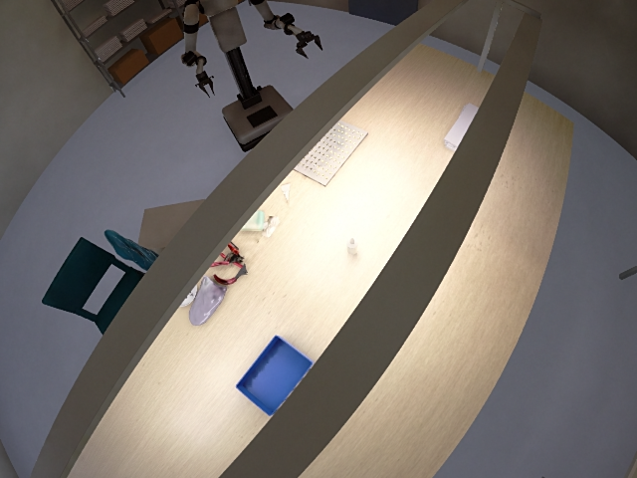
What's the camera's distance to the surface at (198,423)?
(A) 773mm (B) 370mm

A

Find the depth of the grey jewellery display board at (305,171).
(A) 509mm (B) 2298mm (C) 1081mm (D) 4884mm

C

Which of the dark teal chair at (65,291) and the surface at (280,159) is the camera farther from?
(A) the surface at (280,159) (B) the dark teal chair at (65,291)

B

